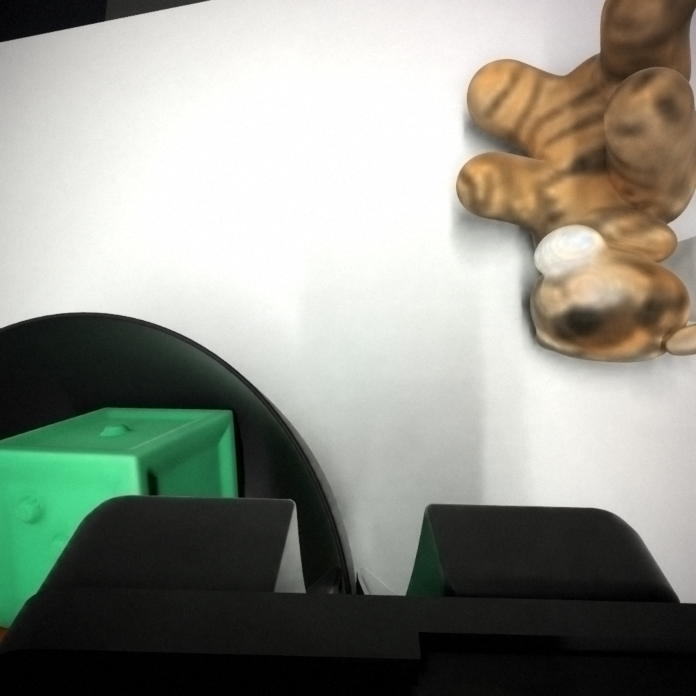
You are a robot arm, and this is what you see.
Along the approach direction, how far must the gripper still advance to reach the brown striped plush toy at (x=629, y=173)? Give it in centimetres. Roughly is fine. Spell it out.
eight centimetres

To center the brown striped plush toy on the gripper's axis, what sideways and vertical motion is required? Give it in centimetres. Roughly is fine. Spell it out.
ten centimetres to the right, ten centimetres up

